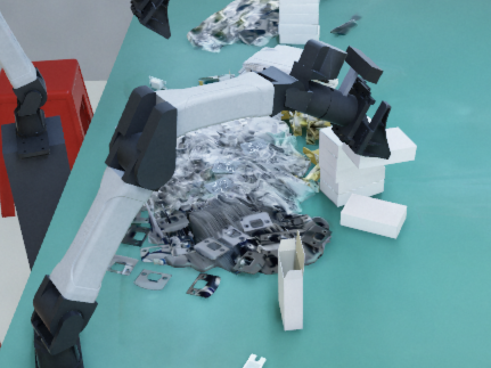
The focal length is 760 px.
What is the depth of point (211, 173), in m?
1.593
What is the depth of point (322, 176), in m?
1.562
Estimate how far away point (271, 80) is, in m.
1.193
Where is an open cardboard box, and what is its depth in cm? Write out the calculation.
Position in the image: (292, 304)
Endpoints: (291, 239), (291, 330)
Size in the image = 330 − 239 = 91 px
True size ≈ 14.9 cm
Distance = focal length × true size ÷ size in the image = 760 × 14.9 ÷ 91 = 124.4 cm
